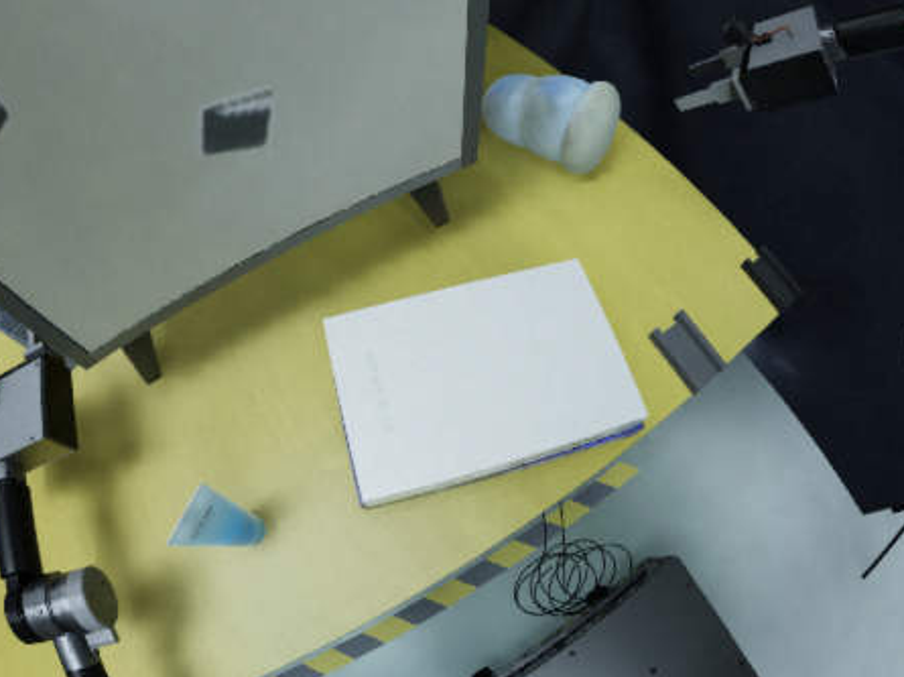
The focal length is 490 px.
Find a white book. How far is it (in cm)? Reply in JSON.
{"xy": [474, 395], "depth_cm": 39.7}
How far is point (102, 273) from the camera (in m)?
0.296
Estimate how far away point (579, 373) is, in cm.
40.3
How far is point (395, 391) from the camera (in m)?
0.400
